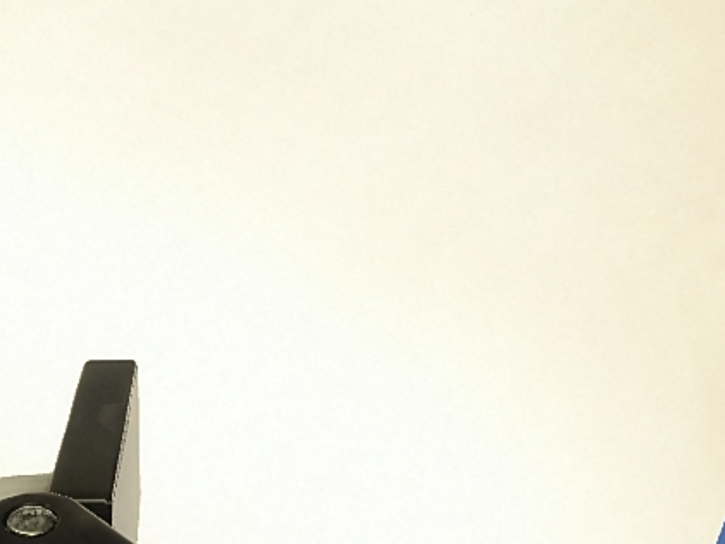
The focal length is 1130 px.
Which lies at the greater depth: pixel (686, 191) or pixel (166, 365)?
pixel (686, 191)

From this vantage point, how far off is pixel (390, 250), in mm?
288 mm

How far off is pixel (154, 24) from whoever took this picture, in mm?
313 mm

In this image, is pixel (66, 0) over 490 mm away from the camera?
no

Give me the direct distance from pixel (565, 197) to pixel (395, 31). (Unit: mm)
68 mm

